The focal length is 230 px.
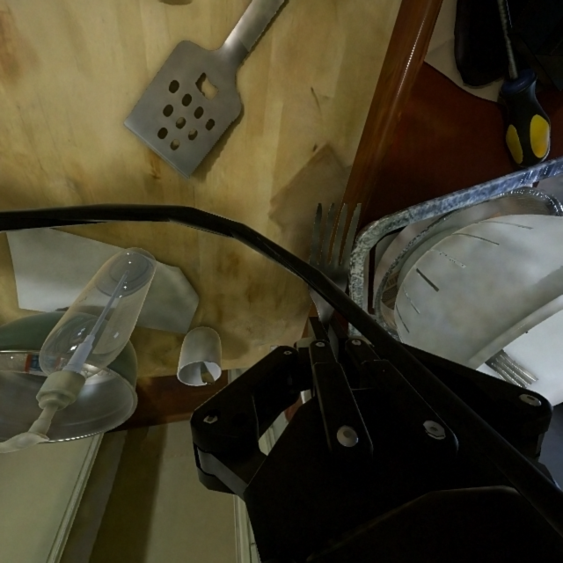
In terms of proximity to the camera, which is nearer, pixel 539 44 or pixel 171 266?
pixel 539 44

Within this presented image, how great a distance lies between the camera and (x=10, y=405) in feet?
1.329

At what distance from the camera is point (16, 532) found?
1.095 m

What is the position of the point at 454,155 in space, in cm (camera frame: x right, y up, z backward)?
(18.2, 13.3, -24.2)

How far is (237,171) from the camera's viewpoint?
0.349 m

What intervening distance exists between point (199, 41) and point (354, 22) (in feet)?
0.620

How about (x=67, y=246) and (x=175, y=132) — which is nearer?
(x=175, y=132)

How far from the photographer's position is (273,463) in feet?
0.216

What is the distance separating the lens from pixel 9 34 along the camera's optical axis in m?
0.231

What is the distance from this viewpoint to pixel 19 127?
0.887ft

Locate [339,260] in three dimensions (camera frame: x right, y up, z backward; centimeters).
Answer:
(7.5, 2.7, -29.6)

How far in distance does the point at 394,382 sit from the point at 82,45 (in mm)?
417

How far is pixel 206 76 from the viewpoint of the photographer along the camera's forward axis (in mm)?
280

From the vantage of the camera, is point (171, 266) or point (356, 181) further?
point (171, 266)

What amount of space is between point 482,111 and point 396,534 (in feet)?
1.075

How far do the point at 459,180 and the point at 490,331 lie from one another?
0.184 m

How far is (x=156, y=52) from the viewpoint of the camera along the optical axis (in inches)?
10.23
